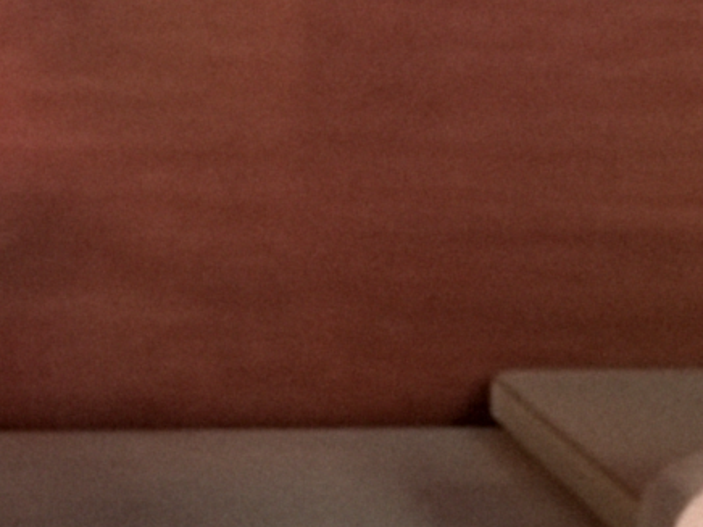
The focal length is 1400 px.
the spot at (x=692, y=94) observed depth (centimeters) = 21.7
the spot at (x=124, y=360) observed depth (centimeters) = 20.9
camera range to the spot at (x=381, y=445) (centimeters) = 20.1
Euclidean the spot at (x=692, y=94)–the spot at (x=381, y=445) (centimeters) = 7.2
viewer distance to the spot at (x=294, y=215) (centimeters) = 21.0
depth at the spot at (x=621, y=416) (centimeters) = 18.9
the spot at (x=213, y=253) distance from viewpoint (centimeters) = 20.9
